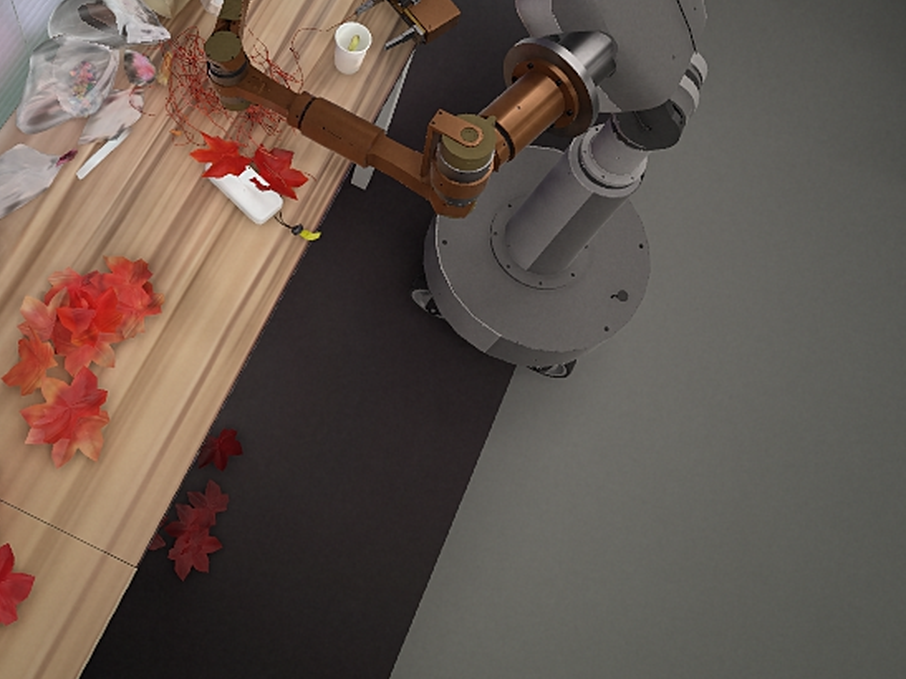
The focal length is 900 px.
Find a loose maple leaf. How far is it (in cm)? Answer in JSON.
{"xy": [43, 360], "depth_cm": 146.1}
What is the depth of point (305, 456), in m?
2.25
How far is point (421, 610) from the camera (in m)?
2.16
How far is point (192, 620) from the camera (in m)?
2.08
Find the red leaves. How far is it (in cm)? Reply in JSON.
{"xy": [187, 535], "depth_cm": 212.0}
